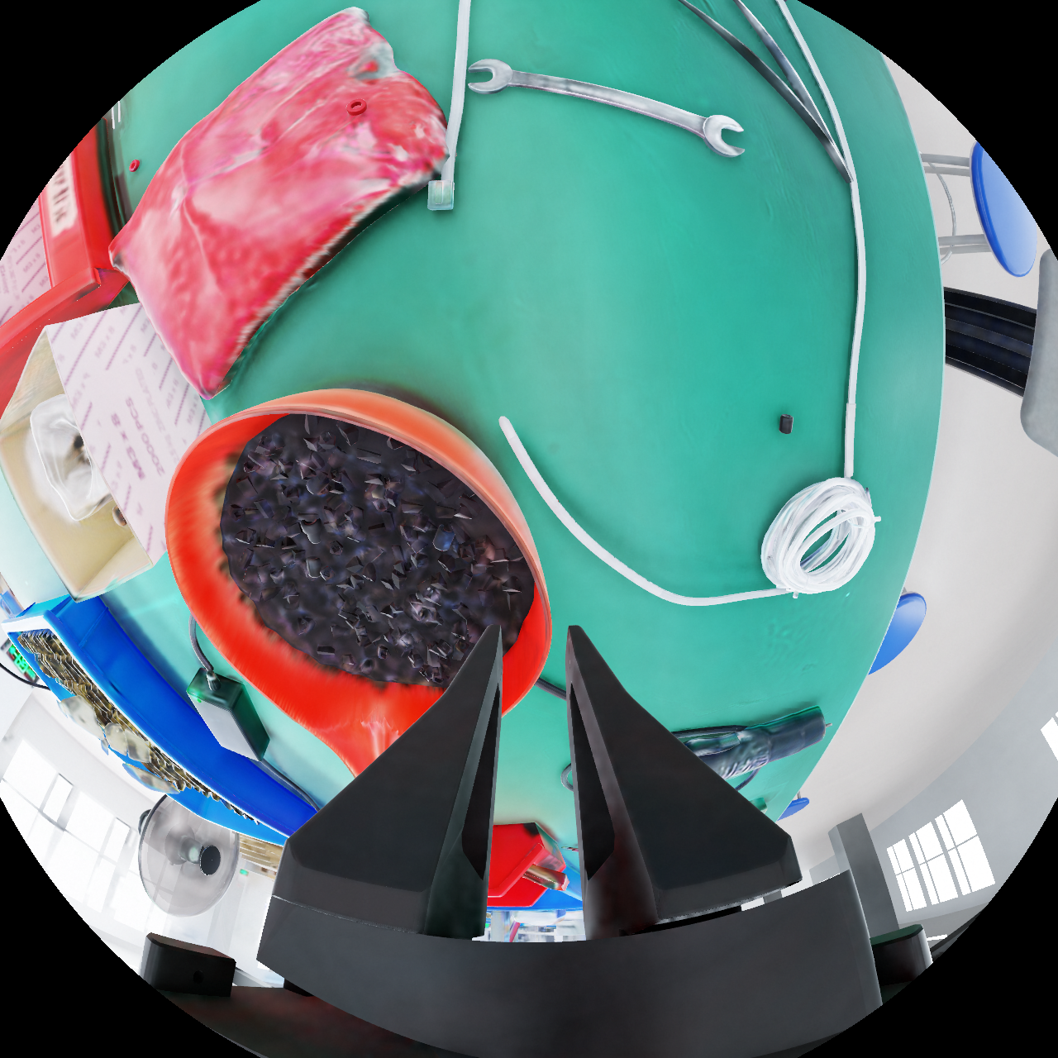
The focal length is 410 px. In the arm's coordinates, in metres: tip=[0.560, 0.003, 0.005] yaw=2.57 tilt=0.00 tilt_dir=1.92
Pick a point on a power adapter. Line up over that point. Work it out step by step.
Power adapter: pixel (239, 716)
Where the gripper would land: (532, 561)
Error right in the picture ~ -0.277 m
Error up in the picture ~ -0.227 m
Picture right, in the arm's axes = (cos(yaw), sin(yaw)) = (cos(2.57), sin(2.57)) = (-0.841, 0.541)
Picture up, in the arm's axes = (-sin(yaw), cos(yaw)) = (-0.541, -0.841)
Move = error right * picture right + error up * picture up = -0.277 * (-0.841, 0.541) + (-0.227) * (-0.541, -0.841) = (0.356, 0.041) m
New position = tip + move = (0.560, 0.003) + (0.356, 0.041) = (0.916, 0.044) m
Length of the move = sqrt(0.356**2 + 0.041**2) = 0.358 m
Lined up before the move (within 0.02 m)? 0.358 >= 0.02, so no
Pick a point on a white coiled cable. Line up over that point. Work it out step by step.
White coiled cable: pixel (788, 521)
Where the gripper would land: (532, 561)
Error right in the picture ~ 0.144 m
Error up in the picture ~ -0.018 m (measured parallel to the ground, though from here the point appears above the landing spot)
Picture right, in the arm's axes = (cos(yaw), sin(yaw)) = (cos(2.57), sin(2.57)) = (-0.841, 0.541)
Picture up, in the arm's axes = (-sin(yaw), cos(yaw)) = (-0.541, -0.841)
Move = error right * picture right + error up * picture up = 0.144 * (-0.841, 0.541) + (-0.018) * (-0.541, -0.841) = (-0.111, 0.093) m
New position = tip + move = (0.560, 0.003) + (-0.111, 0.093) = (0.449, 0.096) m
Length of the move = sqrt((-0.111)**2 + 0.093**2) = 0.145 m
Lined up before the move (within 0.02 m)? 0.145 >= 0.02, so no
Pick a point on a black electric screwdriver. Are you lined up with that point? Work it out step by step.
Black electric screwdriver: pixel (801, 736)
Where the gripper would land: (532, 561)
Error right in the picture ~ 0.271 m
Error up in the picture ~ -0.255 m
Picture right, in the arm's axes = (cos(yaw), sin(yaw)) = (cos(2.57), sin(2.57)) = (-0.841, 0.541)
Picture up, in the arm's axes = (-sin(yaw), cos(yaw)) = (-0.541, -0.841)
Move = error right * picture right + error up * picture up = 0.271 * (-0.841, 0.541) + (-0.255) * (-0.541, -0.841) = (-0.090, 0.361) m
New position = tip + move = (0.560, 0.003) + (-0.090, 0.361) = (0.470, 0.364) m
Length of the move = sqrt((-0.090)**2 + 0.361**2) = 0.372 m
Lined up (within 0.02 m)? 0.372 >= 0.02, so no
